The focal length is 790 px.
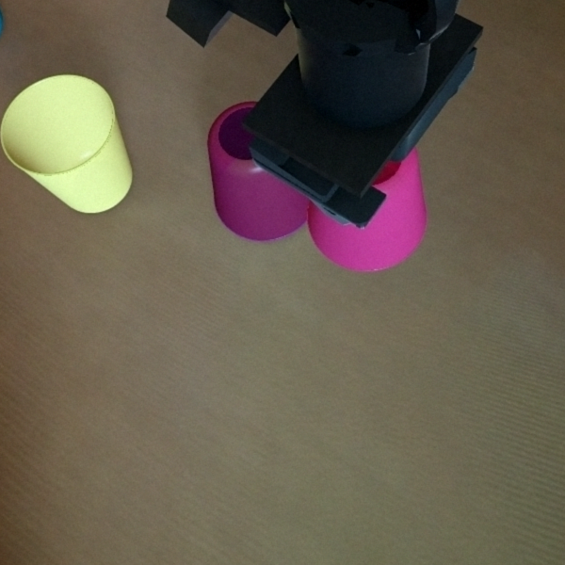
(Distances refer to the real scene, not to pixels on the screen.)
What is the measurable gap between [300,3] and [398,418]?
29.8 cm

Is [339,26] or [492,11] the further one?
[492,11]

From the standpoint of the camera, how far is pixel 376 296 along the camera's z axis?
54.3cm

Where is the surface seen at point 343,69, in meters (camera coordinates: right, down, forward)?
(0.024, -0.084, 0.309)

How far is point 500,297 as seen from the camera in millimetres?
532

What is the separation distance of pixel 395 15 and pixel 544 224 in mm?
301

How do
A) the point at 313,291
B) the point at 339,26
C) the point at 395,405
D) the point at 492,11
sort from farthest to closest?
1. the point at 492,11
2. the point at 313,291
3. the point at 395,405
4. the point at 339,26

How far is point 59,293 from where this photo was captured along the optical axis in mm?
570

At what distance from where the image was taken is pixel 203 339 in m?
0.545

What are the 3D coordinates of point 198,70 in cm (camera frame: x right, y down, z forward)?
(-6.7, -16.9, 62.6)

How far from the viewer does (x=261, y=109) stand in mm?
357

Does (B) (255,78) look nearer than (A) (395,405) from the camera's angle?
No

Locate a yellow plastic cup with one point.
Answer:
(36, 133)

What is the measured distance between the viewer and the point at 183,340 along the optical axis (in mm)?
547

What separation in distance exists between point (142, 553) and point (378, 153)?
302mm

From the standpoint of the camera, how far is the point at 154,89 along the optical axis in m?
0.624

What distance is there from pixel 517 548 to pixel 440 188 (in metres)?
0.246

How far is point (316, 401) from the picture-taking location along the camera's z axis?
52.1 cm
